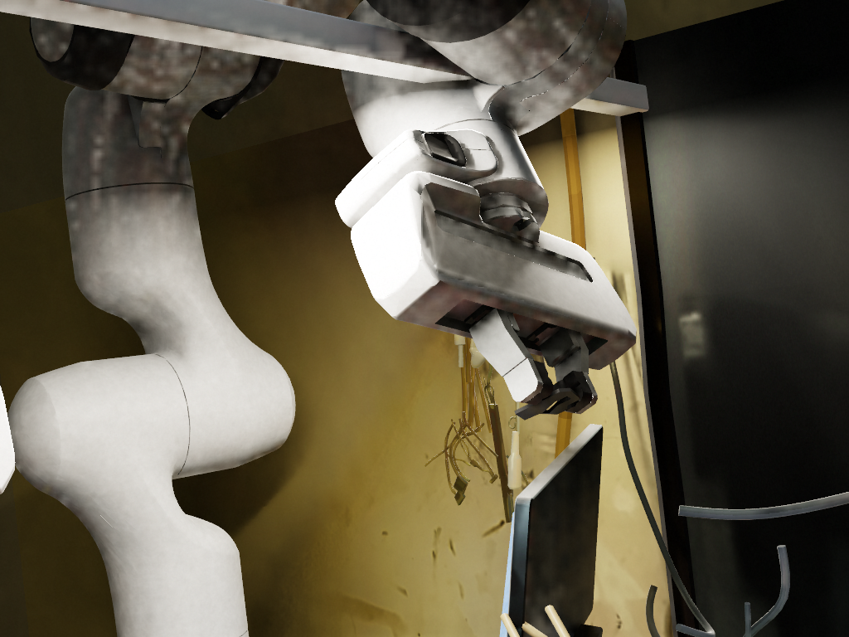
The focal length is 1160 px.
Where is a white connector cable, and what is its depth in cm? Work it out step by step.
Pixel: (516, 479)
Edge pixels: (514, 416), (514, 489)
Span in pixels = 489 - 416 = 73 px
True span ≈ 5.9 cm
Distance from the camera = focal length · true span / span in pixels = 1160 · 5.9 / 73 = 93.8 cm
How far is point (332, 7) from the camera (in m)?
0.81
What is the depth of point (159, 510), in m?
0.95
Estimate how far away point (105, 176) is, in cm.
96.4
